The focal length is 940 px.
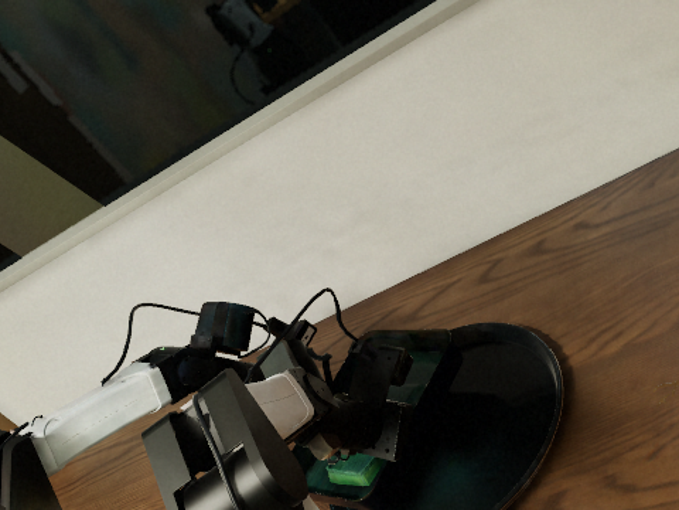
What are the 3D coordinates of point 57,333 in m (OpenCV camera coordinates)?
(-0.527, 0.147, 1.759)

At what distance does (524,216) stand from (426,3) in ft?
1.225

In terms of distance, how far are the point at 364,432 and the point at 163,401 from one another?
260 millimetres

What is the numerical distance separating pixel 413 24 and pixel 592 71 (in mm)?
260

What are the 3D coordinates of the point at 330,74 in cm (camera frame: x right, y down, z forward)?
(-1.4, -26.5, 138.0)

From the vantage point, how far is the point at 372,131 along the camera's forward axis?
4.643 ft

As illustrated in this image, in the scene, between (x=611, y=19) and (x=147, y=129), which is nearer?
(x=611, y=19)

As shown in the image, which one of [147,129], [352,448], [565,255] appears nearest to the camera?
[352,448]

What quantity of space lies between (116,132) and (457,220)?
22.30 inches

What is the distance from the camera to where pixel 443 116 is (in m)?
1.387

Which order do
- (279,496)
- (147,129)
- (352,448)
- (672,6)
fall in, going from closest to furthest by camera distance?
1. (279,496)
2. (352,448)
3. (672,6)
4. (147,129)

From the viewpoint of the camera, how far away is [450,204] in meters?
1.484

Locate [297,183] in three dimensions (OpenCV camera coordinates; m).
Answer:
(-0.066, -0.113, 1.489)

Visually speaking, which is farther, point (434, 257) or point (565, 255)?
point (434, 257)

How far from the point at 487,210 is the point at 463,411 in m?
0.364

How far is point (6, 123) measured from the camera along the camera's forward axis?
1.527 m

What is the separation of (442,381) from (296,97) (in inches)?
18.94

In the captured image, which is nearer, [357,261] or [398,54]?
[398,54]

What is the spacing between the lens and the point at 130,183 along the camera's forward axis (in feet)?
5.171

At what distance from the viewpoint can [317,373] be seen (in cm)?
106.8

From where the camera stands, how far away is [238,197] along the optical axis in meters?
1.518

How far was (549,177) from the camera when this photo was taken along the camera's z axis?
1434 mm

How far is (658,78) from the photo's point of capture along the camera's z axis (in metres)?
1.315
